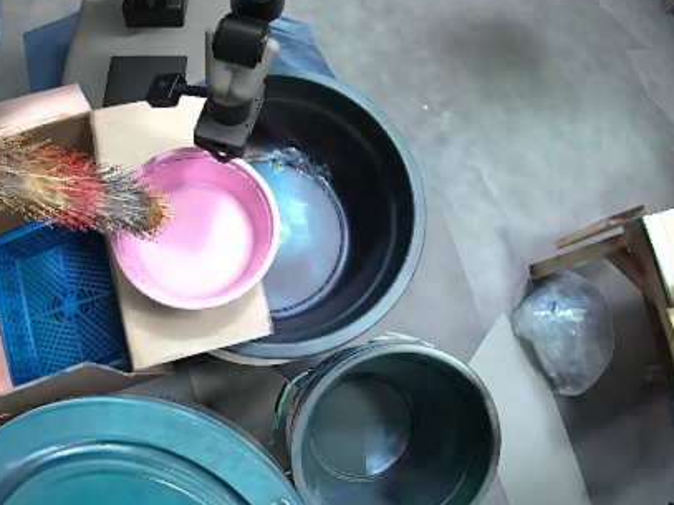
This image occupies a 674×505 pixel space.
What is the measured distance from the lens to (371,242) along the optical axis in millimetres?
1014

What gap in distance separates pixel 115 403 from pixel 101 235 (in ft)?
2.14

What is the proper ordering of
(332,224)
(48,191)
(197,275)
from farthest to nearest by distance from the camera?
(332,224) > (197,275) > (48,191)

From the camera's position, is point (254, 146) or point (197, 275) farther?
point (254, 146)

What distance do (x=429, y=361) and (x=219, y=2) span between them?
1.07m

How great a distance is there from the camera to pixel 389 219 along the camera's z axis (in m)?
0.97

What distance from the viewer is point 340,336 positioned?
32.54 inches

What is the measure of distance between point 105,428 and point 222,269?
333 mm

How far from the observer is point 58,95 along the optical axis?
0.85 meters

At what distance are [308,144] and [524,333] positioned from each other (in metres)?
0.81

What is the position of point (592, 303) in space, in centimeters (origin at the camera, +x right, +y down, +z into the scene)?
(72.9, 14.4, 135.7)

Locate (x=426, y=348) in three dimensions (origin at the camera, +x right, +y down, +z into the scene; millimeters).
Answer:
(140, 151, 799)

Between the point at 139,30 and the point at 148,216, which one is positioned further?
the point at 139,30

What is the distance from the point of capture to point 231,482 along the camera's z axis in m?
0.53

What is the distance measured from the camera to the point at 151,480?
0.51 meters

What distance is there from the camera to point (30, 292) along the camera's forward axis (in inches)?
40.54

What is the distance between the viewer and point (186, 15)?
48.83 inches
